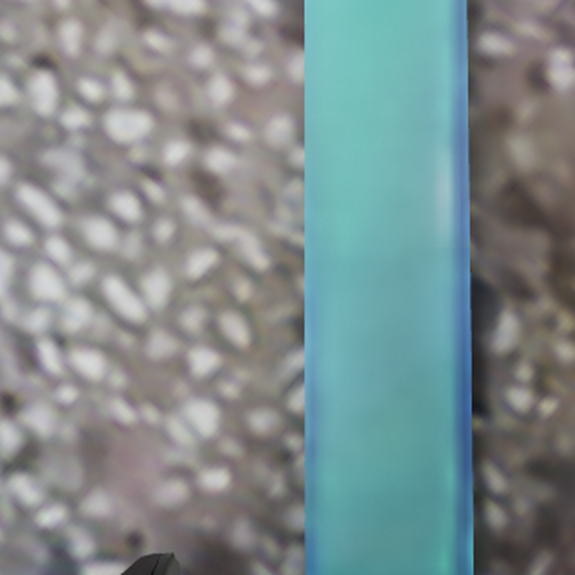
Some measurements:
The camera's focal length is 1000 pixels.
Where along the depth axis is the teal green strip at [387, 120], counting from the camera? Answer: The picture puts the teal green strip at [387, 120] at a depth of 0.099 m.
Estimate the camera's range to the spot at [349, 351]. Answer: From where the picture was taken, the spot at [349, 351] is about 0.101 m away.
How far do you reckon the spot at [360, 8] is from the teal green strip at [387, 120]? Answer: The spot at [360, 8] and the teal green strip at [387, 120] sit about 0.012 m from each other.
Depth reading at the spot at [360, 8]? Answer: The spot at [360, 8] lies at roughly 0.099 m from the camera.
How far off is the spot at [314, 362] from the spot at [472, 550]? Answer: The Euclidean distance from the spot at [472, 550] to the spot at [314, 362] measures 0.024 m.
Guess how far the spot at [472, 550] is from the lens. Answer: The range from the camera to the spot at [472, 550] is 0.102 m.
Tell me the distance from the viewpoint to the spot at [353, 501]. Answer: The spot at [353, 501] sits 0.103 m from the camera.
